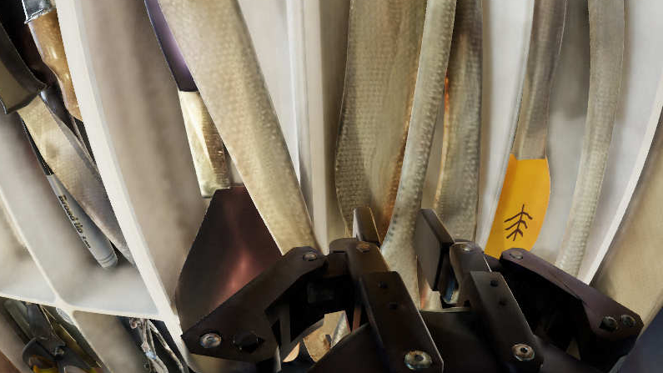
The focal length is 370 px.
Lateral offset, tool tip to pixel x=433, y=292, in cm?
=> 3.1 centimetres right.
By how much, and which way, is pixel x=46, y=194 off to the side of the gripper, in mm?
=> 222 millimetres left.
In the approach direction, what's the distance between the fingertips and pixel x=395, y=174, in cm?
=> 3.5 centimetres.
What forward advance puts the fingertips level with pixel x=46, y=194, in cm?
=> 4.0 centimetres.
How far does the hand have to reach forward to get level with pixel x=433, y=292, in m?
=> 0.011 metres.
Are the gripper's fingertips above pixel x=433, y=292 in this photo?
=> Yes.
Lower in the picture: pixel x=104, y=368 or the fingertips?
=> Pixel x=104, y=368.
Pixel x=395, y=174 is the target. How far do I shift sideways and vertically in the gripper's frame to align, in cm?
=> 0.7 centimetres right, 1.5 centimetres up.
